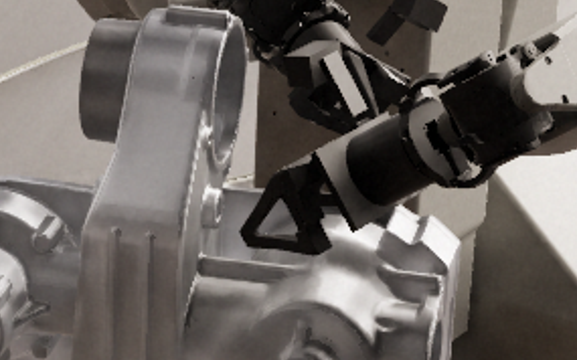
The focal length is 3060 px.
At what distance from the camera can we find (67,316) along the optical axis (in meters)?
2.447

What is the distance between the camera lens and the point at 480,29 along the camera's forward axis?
9.639 feet

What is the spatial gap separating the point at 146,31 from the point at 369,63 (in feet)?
0.811

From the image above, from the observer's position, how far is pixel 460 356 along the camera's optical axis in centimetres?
314.2

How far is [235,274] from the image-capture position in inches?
94.64

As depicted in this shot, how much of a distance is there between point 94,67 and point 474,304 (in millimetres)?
821

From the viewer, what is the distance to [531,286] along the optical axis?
3080 millimetres

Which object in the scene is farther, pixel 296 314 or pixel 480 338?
pixel 480 338

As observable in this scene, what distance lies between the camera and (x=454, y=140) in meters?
2.202

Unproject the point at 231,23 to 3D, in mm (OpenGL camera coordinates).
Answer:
(-44, 123, -2398)

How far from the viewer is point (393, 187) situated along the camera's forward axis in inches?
87.58

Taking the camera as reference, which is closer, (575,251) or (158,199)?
(158,199)

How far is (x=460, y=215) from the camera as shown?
300.1cm

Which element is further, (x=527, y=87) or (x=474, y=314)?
(x=474, y=314)

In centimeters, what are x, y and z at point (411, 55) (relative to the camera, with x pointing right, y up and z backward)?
(11.5, 11.6, -285.9)

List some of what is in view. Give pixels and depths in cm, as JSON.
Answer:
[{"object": "silver metal casting", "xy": [122, 263], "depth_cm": 236.0}]

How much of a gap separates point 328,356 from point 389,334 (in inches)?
2.01

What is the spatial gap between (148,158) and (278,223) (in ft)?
0.505
